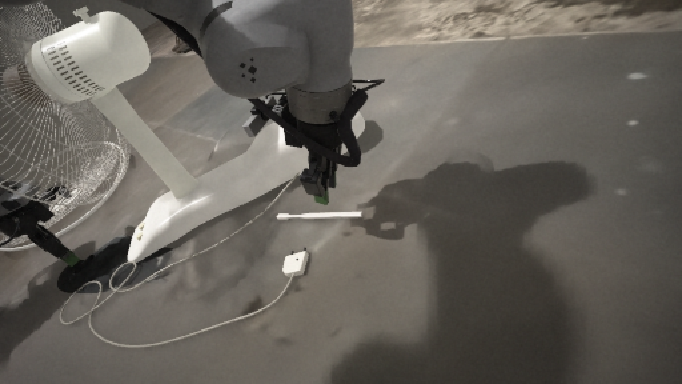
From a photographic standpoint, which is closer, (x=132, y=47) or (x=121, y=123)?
(x=132, y=47)

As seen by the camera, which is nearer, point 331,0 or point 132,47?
point 331,0

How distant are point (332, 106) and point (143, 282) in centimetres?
57.6

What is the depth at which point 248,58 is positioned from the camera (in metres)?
0.390

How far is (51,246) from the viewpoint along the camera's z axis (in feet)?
2.691

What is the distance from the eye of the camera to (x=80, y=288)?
33.86 inches

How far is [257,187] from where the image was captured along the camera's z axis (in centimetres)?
81.7

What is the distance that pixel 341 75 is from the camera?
46.5 centimetres

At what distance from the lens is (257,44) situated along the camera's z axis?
1.262ft

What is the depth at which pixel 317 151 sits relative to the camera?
0.530 m

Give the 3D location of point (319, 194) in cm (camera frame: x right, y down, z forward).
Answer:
(-3.4, 0.3, 58.1)

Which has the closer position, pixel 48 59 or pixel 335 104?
pixel 335 104

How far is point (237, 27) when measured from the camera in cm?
38.2

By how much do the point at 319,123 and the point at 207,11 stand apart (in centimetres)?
18.0

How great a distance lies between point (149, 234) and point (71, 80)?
1.088ft

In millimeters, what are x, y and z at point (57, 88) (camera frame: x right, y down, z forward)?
(-486, -177, 649)

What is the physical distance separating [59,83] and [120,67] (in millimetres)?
104

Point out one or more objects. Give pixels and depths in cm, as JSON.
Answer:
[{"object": "white rod", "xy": [328, 214], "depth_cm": 70.9}, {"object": "white power cord", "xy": [296, 263], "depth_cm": 64.0}]
